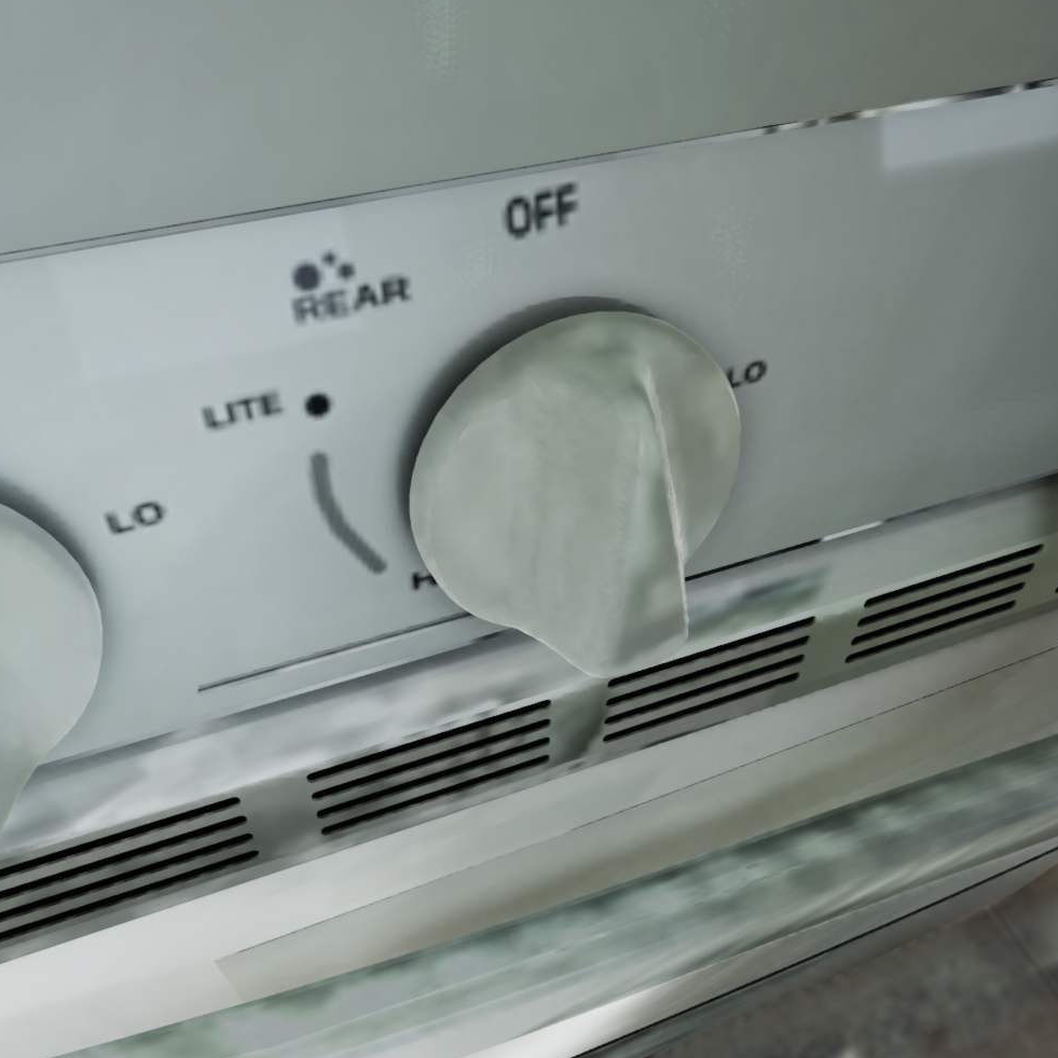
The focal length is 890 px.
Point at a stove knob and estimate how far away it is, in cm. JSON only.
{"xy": [567, 505], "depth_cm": 11.3}
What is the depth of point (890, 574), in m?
0.196
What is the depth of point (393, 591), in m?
0.138
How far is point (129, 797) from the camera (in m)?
0.157
